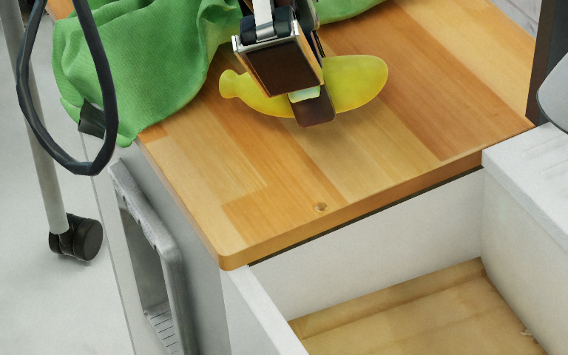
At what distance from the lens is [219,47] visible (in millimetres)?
751

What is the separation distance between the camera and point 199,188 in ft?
2.152

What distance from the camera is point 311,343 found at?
670 millimetres

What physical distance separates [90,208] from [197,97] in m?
0.801

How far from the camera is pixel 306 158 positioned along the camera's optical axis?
26.28 inches

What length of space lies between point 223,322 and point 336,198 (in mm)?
140

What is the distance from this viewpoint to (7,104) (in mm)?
1657

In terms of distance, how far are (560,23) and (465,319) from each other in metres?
0.182

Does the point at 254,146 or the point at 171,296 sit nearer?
the point at 254,146

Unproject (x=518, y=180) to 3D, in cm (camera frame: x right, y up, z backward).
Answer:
(12.7, -0.1, -64.3)

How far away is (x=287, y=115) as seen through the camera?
0.667 metres

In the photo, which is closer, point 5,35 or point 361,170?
point 361,170

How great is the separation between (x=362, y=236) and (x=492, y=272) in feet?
0.339

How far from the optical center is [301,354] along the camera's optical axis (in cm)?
58.1

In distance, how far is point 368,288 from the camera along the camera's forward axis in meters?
0.687

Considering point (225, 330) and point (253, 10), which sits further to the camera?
point (225, 330)

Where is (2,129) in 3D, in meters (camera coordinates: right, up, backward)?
(-0.383, 0.066, -1.617)
